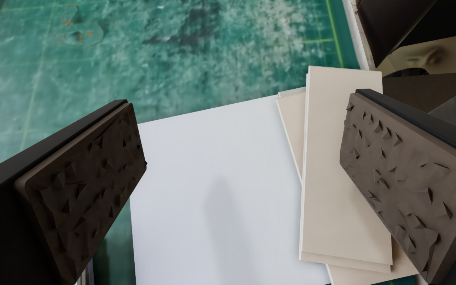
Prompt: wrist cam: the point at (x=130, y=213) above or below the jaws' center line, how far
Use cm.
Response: down 5.7 centimetres

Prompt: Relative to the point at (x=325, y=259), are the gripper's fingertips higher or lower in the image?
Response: higher

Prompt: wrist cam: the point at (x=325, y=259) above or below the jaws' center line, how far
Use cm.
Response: down 6.4 centimetres

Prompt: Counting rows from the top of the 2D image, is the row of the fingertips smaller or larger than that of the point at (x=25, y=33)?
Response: larger

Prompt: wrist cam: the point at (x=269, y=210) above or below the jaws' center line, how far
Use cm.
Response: down 5.4 centimetres

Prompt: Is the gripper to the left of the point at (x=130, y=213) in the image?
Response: no

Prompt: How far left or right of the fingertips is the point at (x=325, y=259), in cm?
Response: right 4.0 centimetres

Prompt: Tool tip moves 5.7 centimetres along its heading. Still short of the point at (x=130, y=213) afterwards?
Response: no

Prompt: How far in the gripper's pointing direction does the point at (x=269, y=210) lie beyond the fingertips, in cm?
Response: approx. 2.6 centimetres

